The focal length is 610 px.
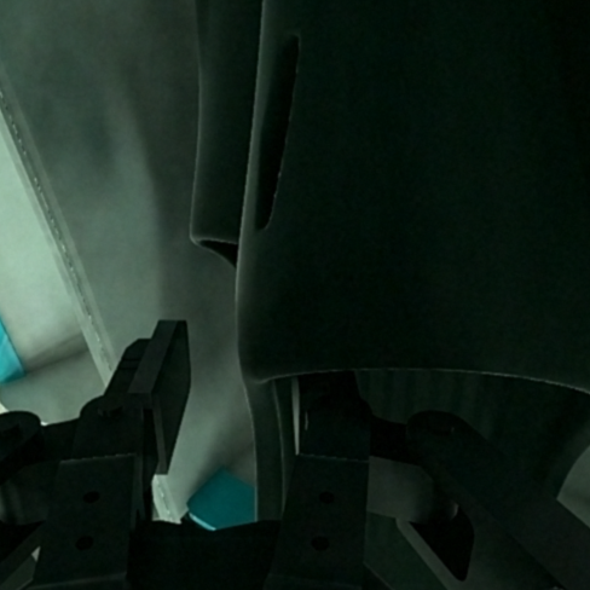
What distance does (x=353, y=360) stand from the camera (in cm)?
11.7

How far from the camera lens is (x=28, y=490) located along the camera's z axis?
11.4cm

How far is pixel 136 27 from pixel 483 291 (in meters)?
0.18

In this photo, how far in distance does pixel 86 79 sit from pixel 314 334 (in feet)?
0.50

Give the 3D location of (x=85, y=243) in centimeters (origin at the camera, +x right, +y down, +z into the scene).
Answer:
(-7.9, -1.9, 23.0)

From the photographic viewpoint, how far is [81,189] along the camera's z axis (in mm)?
225

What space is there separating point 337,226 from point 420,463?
4.7 centimetres

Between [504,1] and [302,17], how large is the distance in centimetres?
4.0

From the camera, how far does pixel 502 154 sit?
11.8cm

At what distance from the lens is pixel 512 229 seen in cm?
11.7

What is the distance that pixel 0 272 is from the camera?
0.41m

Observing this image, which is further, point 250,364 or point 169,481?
point 169,481

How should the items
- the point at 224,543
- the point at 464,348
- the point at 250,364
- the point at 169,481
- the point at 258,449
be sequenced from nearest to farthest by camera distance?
1. the point at 224,543
2. the point at 464,348
3. the point at 250,364
4. the point at 258,449
5. the point at 169,481

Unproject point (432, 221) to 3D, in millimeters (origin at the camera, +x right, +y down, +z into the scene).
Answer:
(26, -14, 116)

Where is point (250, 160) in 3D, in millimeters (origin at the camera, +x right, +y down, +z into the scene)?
(-11, -33, 152)

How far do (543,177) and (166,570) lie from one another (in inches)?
3.81

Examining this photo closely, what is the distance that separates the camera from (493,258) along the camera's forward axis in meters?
0.12

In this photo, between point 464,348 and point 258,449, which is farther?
point 258,449

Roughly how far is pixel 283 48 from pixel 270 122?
16mm

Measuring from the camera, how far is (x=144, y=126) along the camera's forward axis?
0.797 ft

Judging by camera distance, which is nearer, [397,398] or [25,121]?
[397,398]

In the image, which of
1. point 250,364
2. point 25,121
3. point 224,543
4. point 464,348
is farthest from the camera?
point 25,121

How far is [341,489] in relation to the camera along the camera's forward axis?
0.09m
